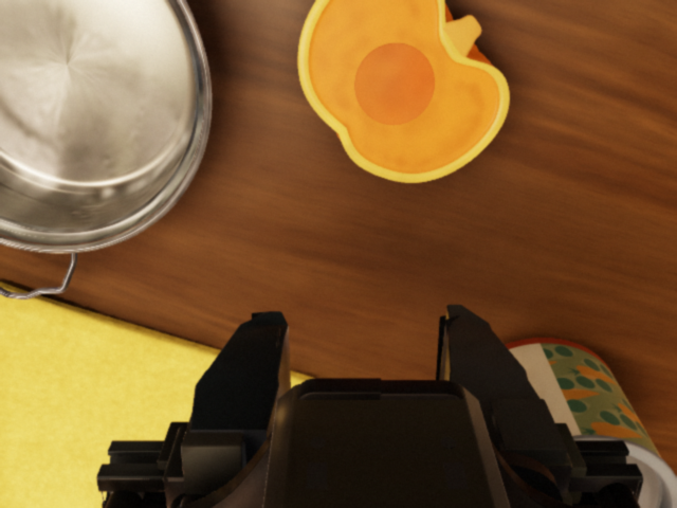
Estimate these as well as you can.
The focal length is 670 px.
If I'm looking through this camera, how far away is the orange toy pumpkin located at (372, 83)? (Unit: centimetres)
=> Approximately 17.8 cm.
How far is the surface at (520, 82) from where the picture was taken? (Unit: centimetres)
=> Approximately 20.5 cm.
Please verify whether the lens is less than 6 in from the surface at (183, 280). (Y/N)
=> N.
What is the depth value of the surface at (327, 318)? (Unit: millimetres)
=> Approximately 243 mm.
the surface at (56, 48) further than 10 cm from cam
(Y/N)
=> Y.
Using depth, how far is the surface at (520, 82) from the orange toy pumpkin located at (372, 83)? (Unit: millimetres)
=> Approximately 54 mm.
